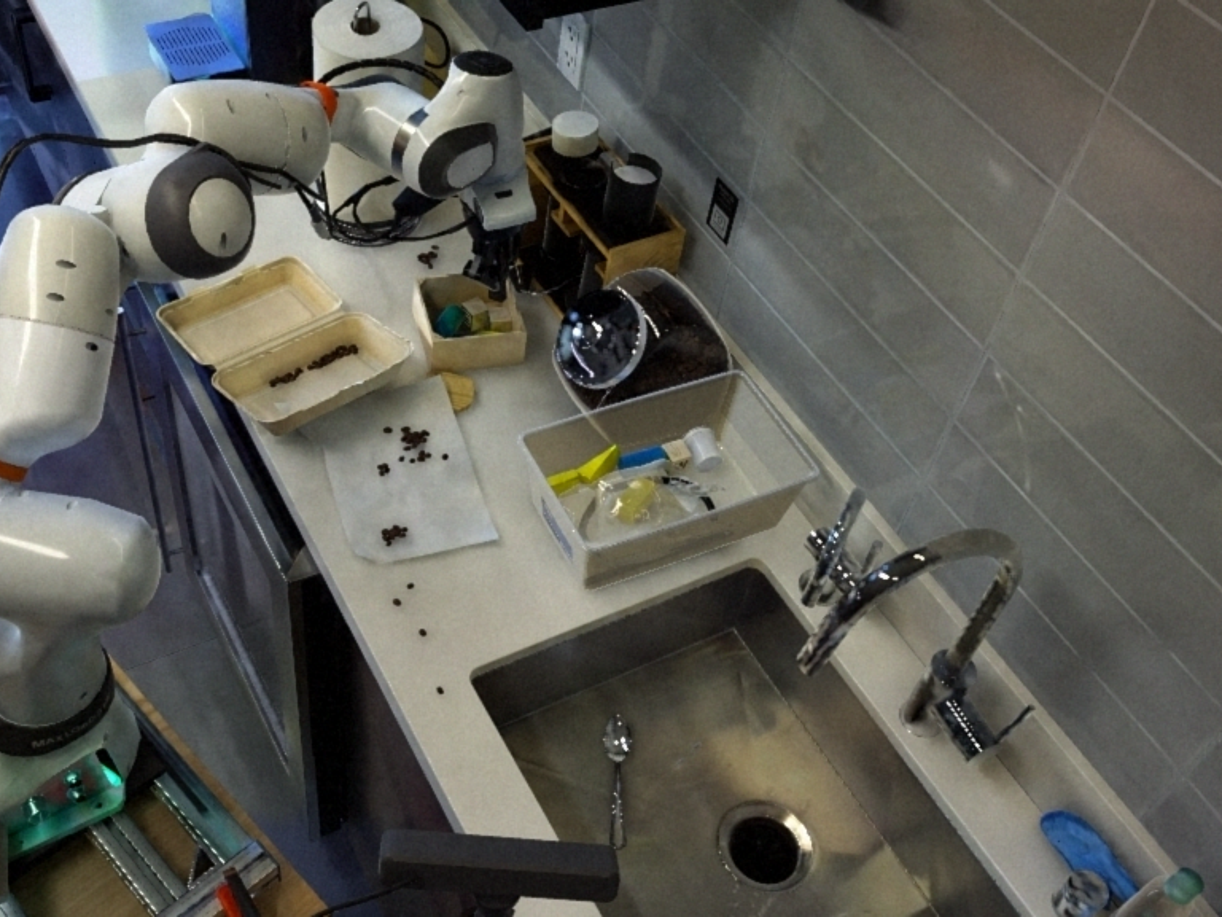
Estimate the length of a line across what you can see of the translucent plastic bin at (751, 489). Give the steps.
Actual span ~ 33.1 cm
Edge pixels: (541, 517), (792, 433)
Apparent span = sqrt((792 - 541)**2 + (517 - 433)**2) = 265 px
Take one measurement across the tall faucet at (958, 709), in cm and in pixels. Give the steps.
Actual span ~ 10.9 cm
Edge pixels: (918, 681), (1002, 740)
Apparent span = sqrt((1002 - 918)**2 + (740 - 681)**2) = 103 px
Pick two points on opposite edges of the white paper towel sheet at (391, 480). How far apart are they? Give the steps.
Actual span ~ 18.2 cm
Edge pixels: (336, 500), (467, 454)
Apparent span = sqrt((467 - 336)**2 + (500 - 454)**2) = 139 px
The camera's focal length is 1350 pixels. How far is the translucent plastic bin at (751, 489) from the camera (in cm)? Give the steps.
Depth = focal length * actual span / apparent span = 1350 * 33.1 / 265 = 168.6 cm
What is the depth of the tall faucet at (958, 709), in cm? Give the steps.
Depth = focal length * actual span / apparent span = 1350 * 10.9 / 103 = 142.9 cm
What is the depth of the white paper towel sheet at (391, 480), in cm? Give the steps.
Depth = focal length * actual span / apparent span = 1350 * 18.2 / 139 = 176.8 cm
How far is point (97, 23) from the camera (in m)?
2.310
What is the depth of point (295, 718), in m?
1.927
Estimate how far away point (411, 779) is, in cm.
164.3
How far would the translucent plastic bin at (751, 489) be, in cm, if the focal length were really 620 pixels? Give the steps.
Depth = focal length * actual span / apparent span = 620 * 33.1 / 265 = 77.4 cm
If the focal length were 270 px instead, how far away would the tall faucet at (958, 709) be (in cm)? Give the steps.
Depth = focal length * actual span / apparent span = 270 * 10.9 / 103 = 28.6 cm
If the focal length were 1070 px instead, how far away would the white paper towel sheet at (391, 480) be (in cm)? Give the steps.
Depth = focal length * actual span / apparent span = 1070 * 18.2 / 139 = 140.1 cm
